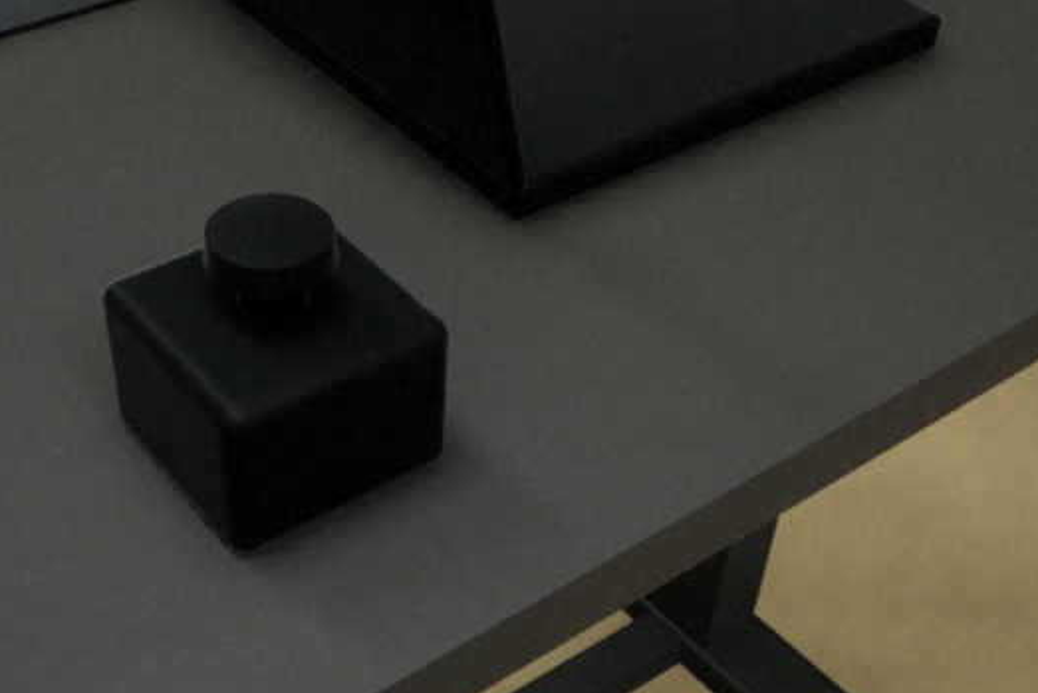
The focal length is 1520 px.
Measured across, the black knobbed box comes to 96 mm.
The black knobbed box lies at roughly 439 mm from the camera.
